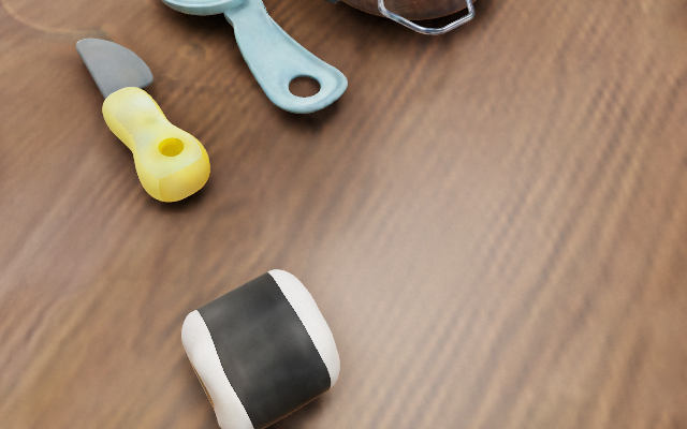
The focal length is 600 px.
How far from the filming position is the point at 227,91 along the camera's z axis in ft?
0.755

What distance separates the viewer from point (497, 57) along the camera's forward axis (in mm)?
251

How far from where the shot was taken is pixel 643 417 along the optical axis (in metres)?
0.184

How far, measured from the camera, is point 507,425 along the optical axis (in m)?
0.179

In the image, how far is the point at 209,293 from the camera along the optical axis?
0.191 metres

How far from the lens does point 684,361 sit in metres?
0.194

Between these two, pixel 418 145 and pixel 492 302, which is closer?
pixel 492 302

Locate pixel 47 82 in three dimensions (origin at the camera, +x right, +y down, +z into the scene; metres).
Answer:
(-0.110, -0.049, 0.225)

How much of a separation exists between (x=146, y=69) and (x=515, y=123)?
14.1 cm

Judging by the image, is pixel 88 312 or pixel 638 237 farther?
pixel 638 237

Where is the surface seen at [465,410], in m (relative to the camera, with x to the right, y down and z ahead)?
(0.036, 0.059, 0.181)

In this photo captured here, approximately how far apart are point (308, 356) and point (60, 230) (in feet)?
0.324

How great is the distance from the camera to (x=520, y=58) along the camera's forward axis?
0.252 metres

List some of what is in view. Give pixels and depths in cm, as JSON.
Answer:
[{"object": "light blue brush", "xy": [253, 38], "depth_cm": 23.5}, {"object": "black white cylinder", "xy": [263, 358], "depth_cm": 15.2}, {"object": "yellow knife", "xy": [143, 123], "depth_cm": 20.0}]

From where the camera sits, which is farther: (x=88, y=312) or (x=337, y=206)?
(x=337, y=206)

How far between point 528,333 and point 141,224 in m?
0.132

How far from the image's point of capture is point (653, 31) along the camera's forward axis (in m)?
0.266

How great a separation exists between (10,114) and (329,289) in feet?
0.432
